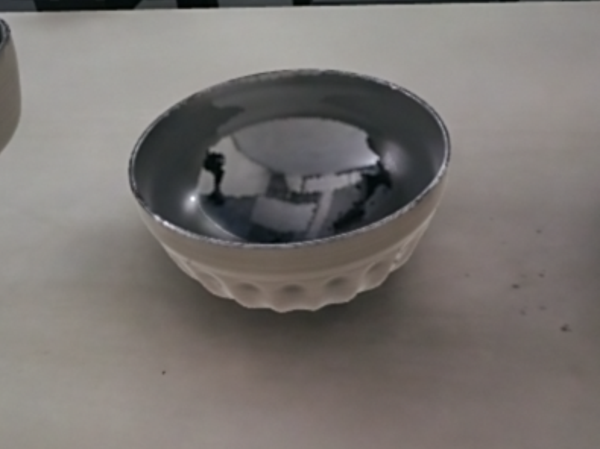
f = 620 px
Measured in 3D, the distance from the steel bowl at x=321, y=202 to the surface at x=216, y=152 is 61 mm.
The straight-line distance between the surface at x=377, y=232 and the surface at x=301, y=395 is 75 mm.
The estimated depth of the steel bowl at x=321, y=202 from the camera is 319 mm.
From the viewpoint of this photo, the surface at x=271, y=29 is 525 mm away.
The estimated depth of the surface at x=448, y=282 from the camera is 285 mm.
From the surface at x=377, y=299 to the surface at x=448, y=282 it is 34 mm.
